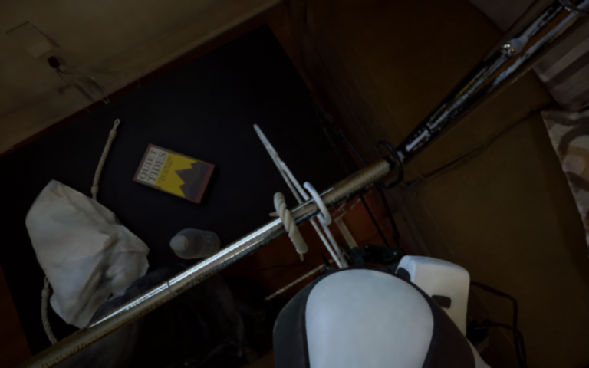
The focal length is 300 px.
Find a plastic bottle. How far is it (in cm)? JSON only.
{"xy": [210, 242], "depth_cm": 65.8}
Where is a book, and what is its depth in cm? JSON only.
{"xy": [182, 169], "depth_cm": 76.9}
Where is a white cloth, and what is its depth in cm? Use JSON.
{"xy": [93, 234], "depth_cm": 71.6}
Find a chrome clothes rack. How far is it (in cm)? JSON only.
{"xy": [508, 64], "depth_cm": 16.9}
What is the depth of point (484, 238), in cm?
73.8
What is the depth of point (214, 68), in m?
0.85
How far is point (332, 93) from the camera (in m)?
1.09
